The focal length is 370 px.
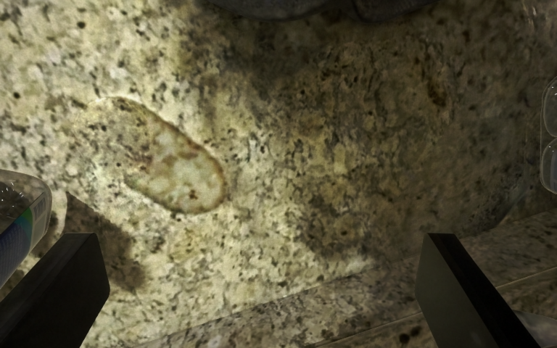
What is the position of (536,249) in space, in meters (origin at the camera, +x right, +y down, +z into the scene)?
(0.256, 0.075, 0.363)

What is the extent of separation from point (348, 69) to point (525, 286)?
239 millimetres

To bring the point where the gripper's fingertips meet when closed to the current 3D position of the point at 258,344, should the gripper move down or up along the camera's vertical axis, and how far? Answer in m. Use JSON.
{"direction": "down", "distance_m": 0.144}

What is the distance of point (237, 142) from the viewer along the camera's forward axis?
32.2cm

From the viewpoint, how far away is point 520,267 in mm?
349

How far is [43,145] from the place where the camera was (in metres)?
0.296

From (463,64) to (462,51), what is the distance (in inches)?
0.46

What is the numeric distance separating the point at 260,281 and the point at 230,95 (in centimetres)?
19.6

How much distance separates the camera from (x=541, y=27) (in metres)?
0.327

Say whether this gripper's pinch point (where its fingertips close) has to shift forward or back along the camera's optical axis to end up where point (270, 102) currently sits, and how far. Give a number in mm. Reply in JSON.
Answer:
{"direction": "forward", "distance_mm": 201}

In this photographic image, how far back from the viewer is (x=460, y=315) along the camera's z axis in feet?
0.249

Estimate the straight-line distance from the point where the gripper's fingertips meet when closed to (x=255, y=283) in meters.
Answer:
0.287

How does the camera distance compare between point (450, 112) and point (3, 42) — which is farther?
point (450, 112)

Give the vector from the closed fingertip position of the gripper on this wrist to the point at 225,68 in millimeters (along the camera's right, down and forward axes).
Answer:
(-38, -104, 185)

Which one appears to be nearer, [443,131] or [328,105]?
[328,105]

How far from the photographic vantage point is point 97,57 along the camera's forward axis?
0.279m

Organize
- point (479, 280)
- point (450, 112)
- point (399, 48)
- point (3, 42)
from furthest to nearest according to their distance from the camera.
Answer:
point (450, 112)
point (399, 48)
point (3, 42)
point (479, 280)

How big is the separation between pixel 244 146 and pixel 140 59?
0.355 feet

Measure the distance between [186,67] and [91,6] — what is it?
0.252ft

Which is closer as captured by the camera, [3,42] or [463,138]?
[3,42]

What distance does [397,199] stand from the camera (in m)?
0.371

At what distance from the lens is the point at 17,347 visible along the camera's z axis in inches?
2.60

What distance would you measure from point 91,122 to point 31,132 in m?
0.047

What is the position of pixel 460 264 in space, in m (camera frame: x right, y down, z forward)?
(0.041, 0.020, 0.082)

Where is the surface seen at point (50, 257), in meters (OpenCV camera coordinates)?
(-0.053, 0.019, 0.084)

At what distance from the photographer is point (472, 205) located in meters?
0.390

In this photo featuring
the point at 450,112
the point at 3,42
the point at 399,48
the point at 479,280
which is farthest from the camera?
the point at 450,112
